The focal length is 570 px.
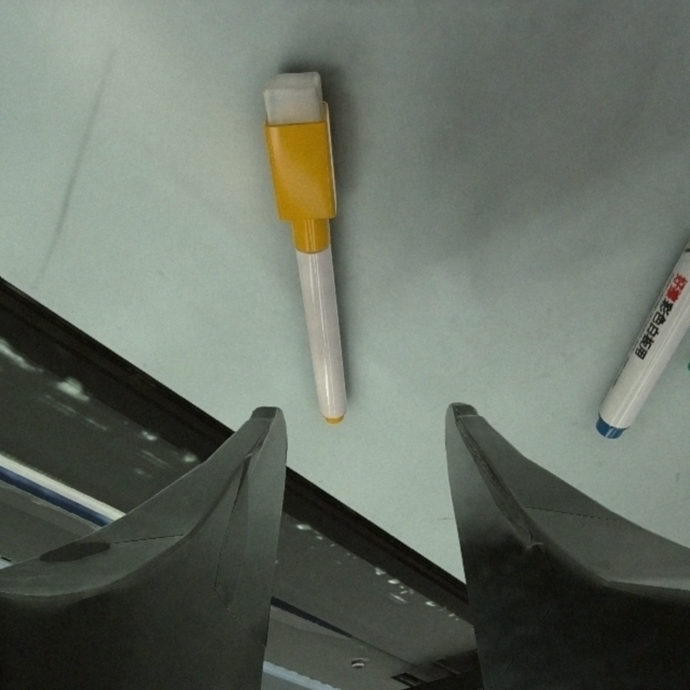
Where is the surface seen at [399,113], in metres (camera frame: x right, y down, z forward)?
(0.012, -0.053, 0.131)

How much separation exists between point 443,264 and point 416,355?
35 millimetres

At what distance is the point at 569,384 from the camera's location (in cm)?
19.4

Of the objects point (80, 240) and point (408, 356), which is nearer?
point (80, 240)

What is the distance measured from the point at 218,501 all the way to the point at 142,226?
8.8 cm

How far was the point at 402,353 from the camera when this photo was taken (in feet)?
0.599

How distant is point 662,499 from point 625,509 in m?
0.015

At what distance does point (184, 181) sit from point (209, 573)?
0.095 meters

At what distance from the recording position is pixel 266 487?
0.126 metres

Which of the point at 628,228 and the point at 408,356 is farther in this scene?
the point at 408,356

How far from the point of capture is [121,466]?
0.698ft

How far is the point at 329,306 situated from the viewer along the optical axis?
0.157 metres

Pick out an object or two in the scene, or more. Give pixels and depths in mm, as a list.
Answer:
- white pen (313, 278): 149 mm

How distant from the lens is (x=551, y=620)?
7.2cm

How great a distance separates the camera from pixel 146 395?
0.218 metres

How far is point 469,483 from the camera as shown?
0.388ft

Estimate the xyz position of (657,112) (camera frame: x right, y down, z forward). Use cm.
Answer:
(7.2, -5.4, 13.2)

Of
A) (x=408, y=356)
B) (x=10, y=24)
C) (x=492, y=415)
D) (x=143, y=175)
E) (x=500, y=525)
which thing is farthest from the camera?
(x=492, y=415)
